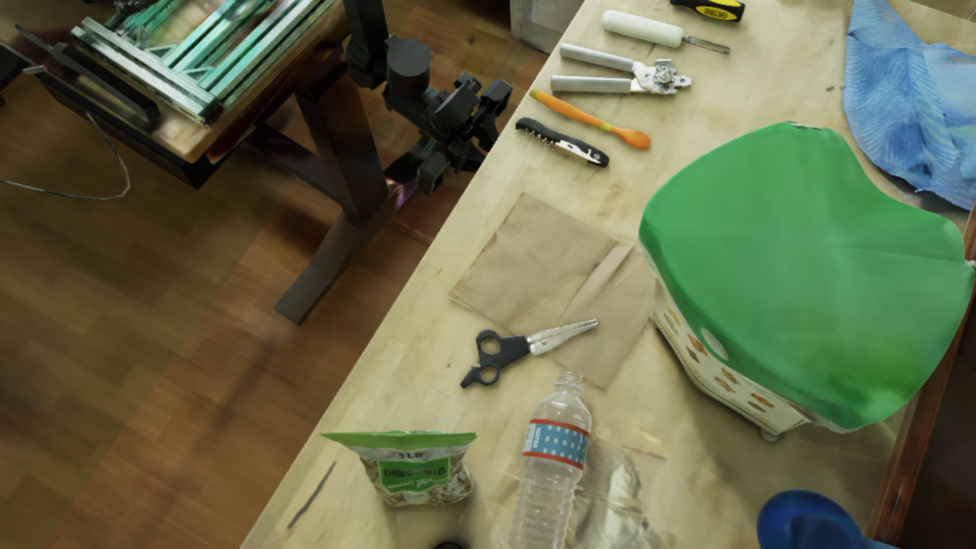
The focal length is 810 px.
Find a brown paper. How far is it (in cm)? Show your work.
Location: (552, 273)
Opposite edges: (490, 238), (641, 330)
Size in the image = √((641 - 490)² + (330 - 238)²) = 177 px
Physical size ≈ 20.9 cm
Depth = focal length · physical size / size in the image = 810 · 20.9 / 177 = 95.6 cm
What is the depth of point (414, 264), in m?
1.96
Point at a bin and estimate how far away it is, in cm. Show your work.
Location: (781, 338)
Opposite edges: (666, 181), (924, 382)
Size in the image = √((924 - 666)² + (382 - 181)²) = 327 px
Physical size ≈ 27.3 cm
Depth = focal length · physical size / size in the image = 810 · 27.3 / 327 = 67.6 cm
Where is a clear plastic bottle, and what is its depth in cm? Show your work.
Location: (542, 475)
Opposite edges: (521, 455), (584, 467)
Size in the image = √((584 - 521)² + (467 - 455)²) = 64 px
Physical size ≈ 6.4 cm
Depth = focal length · physical size / size in the image = 810 · 6.4 / 64 = 81.0 cm
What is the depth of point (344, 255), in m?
1.83
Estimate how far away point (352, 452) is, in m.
0.87
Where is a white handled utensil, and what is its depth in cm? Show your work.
Location: (660, 36)
Opposite edges: (601, 18), (730, 50)
Size in the image = √((730 - 601)² + (50 - 18)²) = 133 px
Physical size ≈ 17.5 cm
Depth = focal length · physical size / size in the image = 810 · 17.5 / 133 = 106.6 cm
